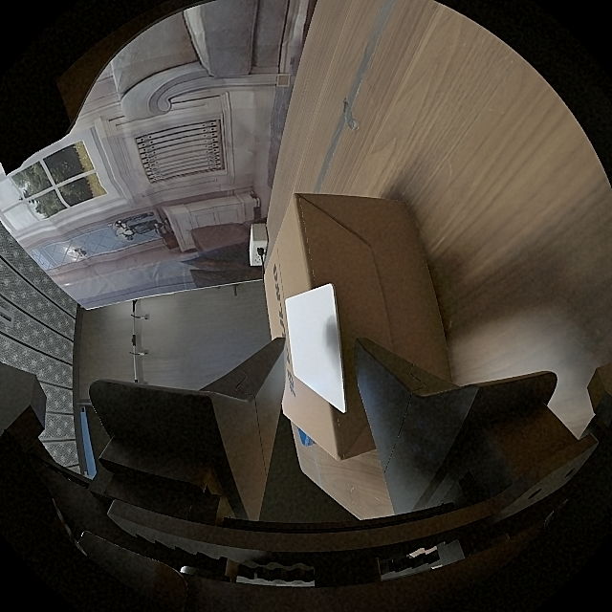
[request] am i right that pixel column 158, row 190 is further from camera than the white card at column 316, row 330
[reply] yes
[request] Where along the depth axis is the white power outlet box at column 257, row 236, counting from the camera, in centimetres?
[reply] about 74.6 centimetres
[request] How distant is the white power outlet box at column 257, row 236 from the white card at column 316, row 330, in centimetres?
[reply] about 67.5 centimetres
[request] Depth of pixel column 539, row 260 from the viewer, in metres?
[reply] about 0.085 metres
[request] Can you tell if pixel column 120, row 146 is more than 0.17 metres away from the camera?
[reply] yes
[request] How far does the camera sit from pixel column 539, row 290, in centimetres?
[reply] about 8.7 centimetres
